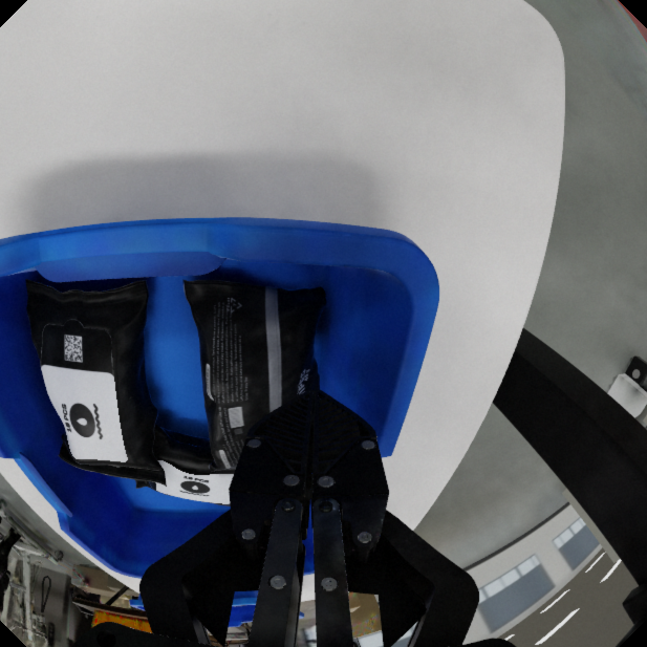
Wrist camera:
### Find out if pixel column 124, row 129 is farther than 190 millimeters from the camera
No.

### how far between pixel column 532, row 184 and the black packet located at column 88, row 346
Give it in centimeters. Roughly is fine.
Approximately 32 centimeters.

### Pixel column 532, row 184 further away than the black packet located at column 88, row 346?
Yes.

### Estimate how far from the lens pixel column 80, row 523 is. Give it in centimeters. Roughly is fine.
Approximately 15 centimeters.

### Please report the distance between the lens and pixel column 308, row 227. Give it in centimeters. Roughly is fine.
Approximately 9 centimeters.

